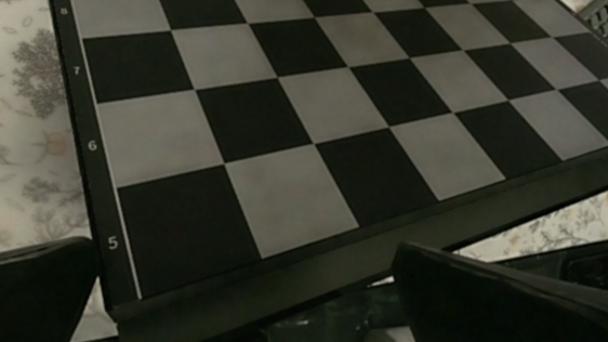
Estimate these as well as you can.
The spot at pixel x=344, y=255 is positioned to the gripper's right.
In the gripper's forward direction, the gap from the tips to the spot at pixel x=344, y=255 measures 2.4 cm.
